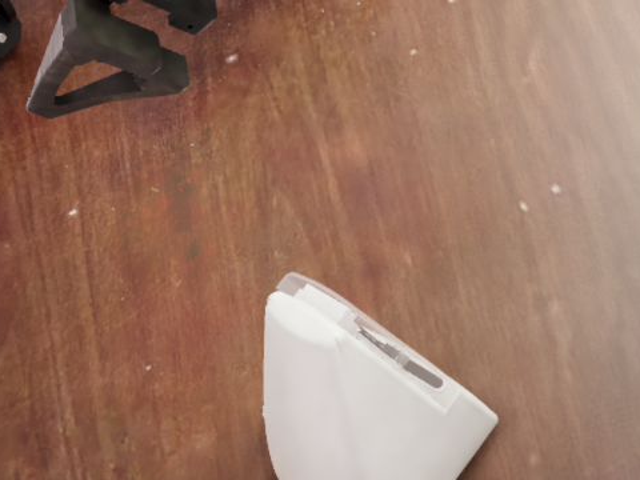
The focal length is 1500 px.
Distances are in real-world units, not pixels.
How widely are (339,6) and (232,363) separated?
274 millimetres

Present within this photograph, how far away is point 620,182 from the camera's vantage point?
933mm

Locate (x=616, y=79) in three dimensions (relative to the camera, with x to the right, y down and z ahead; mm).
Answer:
(191, -104, 969)

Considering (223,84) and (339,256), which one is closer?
(339,256)

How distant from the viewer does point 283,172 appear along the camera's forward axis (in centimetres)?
98.6

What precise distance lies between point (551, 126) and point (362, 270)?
154 mm

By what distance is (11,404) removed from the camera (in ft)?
3.094

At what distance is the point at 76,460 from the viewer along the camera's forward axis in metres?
0.916

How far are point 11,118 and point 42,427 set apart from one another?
0.240 meters

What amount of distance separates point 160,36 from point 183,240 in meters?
0.169

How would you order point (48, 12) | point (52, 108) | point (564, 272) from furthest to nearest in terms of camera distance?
point (48, 12), point (564, 272), point (52, 108)

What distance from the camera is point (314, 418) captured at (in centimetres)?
74.7

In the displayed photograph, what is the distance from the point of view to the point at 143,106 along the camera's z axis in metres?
1.034

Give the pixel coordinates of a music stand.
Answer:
[0,27]

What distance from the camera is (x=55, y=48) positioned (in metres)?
0.662

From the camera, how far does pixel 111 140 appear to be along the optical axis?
1026 mm

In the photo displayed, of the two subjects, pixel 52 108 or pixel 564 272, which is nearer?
pixel 52 108

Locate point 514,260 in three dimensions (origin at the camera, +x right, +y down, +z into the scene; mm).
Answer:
(119, 13, 922)
